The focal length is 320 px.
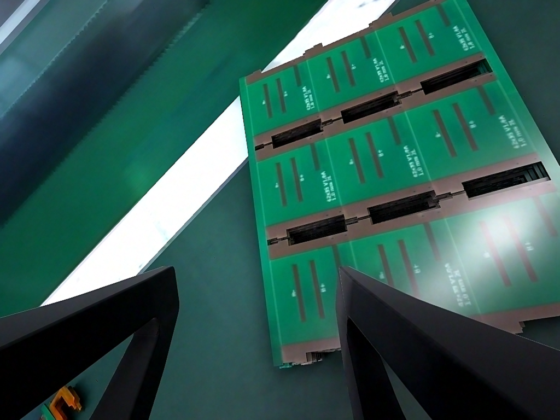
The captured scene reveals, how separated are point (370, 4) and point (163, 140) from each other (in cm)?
16.8

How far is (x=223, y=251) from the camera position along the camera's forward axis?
182mm

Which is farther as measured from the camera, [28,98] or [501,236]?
[28,98]

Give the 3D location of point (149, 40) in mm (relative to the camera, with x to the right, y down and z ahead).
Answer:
(-120, -156, 294)

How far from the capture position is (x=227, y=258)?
7.07 inches

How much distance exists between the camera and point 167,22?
0.293 m

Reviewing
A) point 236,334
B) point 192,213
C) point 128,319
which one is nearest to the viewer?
point 128,319

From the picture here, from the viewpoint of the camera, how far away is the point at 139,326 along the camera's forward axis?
0.066m

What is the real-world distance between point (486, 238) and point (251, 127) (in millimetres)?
116

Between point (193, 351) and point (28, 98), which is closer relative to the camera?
point (193, 351)

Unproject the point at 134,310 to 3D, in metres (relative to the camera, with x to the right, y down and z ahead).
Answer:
(-0.029, 0.020, 0.064)

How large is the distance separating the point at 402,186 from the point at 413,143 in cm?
1.9

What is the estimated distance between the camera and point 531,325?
0.119 m

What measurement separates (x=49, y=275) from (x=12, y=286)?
4.1 centimetres

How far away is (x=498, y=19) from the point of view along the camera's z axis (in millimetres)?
165

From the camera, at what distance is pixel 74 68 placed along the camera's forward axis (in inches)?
13.08

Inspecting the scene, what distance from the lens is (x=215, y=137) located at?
21.0 centimetres

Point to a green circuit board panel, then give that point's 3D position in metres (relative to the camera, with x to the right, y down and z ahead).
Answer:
(493, 269), at (0.072, 0.020, 0.107)
